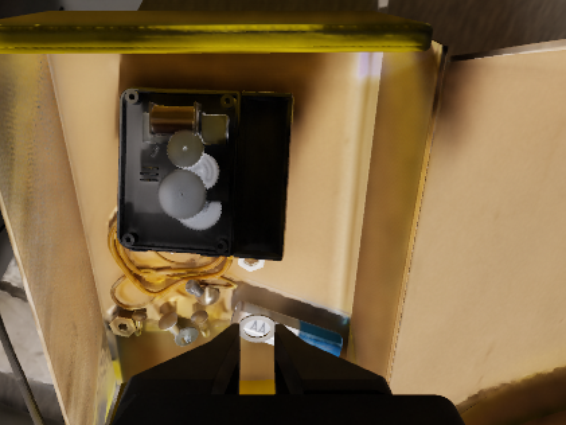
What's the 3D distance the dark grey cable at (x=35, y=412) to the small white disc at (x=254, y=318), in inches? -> 4.2
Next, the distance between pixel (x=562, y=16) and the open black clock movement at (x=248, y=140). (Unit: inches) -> 4.6
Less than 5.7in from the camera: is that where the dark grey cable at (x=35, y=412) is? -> nope
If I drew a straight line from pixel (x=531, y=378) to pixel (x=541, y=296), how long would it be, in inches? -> 1.8
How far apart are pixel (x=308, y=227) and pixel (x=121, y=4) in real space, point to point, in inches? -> 23.0
